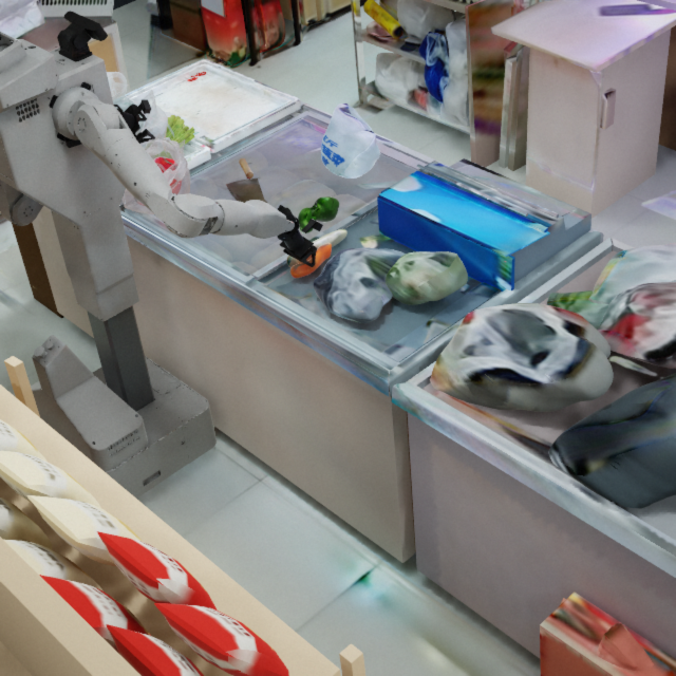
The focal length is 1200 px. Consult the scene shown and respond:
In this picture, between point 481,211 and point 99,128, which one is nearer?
point 99,128

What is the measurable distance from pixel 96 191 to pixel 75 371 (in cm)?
66.9

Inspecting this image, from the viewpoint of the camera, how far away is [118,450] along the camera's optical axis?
4137 millimetres

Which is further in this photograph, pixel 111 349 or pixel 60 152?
pixel 111 349

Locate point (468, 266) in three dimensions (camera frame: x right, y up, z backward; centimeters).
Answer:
(41.4, 22.6, -382.0)

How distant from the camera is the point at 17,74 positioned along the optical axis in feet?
11.152

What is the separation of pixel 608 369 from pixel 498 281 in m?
0.646

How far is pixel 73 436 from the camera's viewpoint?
414.7cm

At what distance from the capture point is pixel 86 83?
11.844 ft

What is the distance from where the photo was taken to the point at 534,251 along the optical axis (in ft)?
12.383

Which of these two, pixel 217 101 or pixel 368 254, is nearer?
pixel 368 254

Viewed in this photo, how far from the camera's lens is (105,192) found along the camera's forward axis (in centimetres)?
382.3

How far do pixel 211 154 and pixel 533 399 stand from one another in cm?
188.9

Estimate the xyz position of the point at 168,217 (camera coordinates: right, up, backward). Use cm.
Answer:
(-47.1, 33.6, -334.5)

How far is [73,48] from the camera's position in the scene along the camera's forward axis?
3.595 m

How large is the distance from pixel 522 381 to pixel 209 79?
2.400 m

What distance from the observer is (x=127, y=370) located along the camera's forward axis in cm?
425.8
